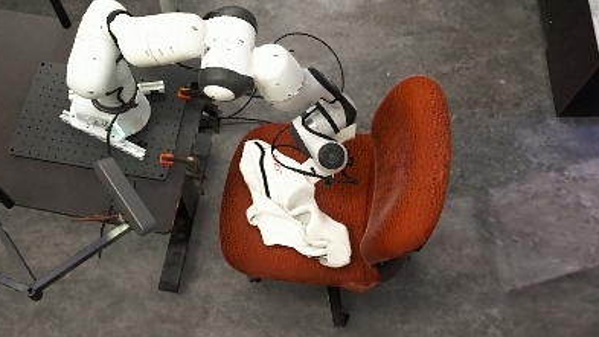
Let me know the depth of the white cloth at (296,224). Give it in metres. Just the number. -> 2.13
Compute the depth of the surface at (450,223) in camera coordinates. Give it in metres. Just the number. -> 2.70
Looking at this photo, what's the depth of the surface at (44,333), in metres? Just the number. -> 2.51
